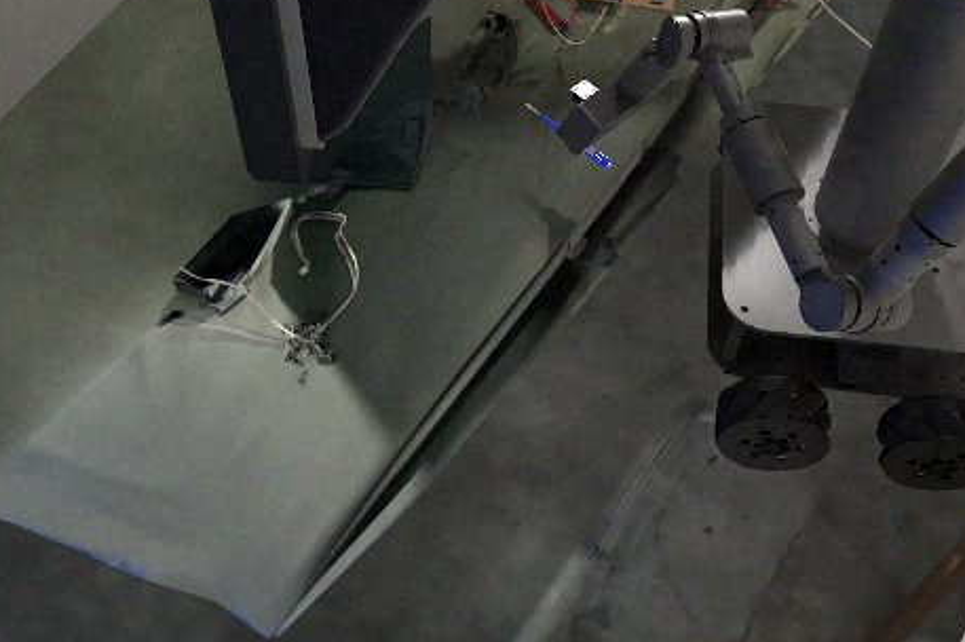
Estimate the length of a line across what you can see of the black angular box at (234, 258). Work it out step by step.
Actual size ~ 19.2 cm
Endpoints: (199, 297), (290, 198)
Apparent size = sqrt((290 - 199)**2 + (297 - 198)**2) = 134 px
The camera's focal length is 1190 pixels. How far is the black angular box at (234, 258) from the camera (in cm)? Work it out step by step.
Distance = focal length * actual size / apparent size = 1190 * 19.2 / 134 = 170.5 cm
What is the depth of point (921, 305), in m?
1.840
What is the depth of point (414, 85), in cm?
182.9
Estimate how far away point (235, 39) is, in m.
1.481
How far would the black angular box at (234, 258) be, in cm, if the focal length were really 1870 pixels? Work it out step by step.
Distance = focal length * actual size / apparent size = 1870 * 19.2 / 134 = 267.9 cm
